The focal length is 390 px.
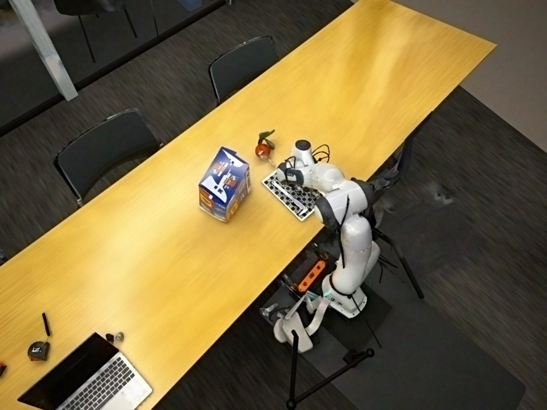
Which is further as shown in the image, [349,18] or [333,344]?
[349,18]

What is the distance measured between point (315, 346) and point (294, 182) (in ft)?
2.571

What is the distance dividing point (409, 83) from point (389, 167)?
0.548m

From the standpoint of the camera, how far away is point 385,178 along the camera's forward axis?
198.9 cm

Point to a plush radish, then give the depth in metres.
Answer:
(260, 150), 2.020 metres

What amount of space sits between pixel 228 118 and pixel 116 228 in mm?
849

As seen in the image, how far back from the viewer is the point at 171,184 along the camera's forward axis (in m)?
1.957

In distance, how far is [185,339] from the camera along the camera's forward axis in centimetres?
163.3

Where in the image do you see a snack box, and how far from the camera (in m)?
(228,167), 1.763 m

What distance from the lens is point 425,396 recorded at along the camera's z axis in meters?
1.731

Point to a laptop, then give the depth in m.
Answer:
[124,389], 1.518 m

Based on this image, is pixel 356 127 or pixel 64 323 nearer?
pixel 64 323

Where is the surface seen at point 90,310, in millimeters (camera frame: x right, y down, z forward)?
(-784, 453, 1648)

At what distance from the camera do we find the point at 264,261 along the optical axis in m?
1.821

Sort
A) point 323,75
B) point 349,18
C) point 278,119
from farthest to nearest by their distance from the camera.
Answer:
point 349,18
point 323,75
point 278,119

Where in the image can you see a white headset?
(310, 327)

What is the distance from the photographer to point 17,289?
166.0 cm

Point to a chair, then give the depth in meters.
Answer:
(129, 140), 1.976 meters

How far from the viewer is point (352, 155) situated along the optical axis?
2.148 meters

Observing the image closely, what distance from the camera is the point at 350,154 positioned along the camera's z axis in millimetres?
2150

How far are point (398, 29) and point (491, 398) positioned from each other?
7.511ft

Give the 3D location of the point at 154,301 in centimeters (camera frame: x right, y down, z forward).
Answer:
(-52.3, 42.3, 169.2)
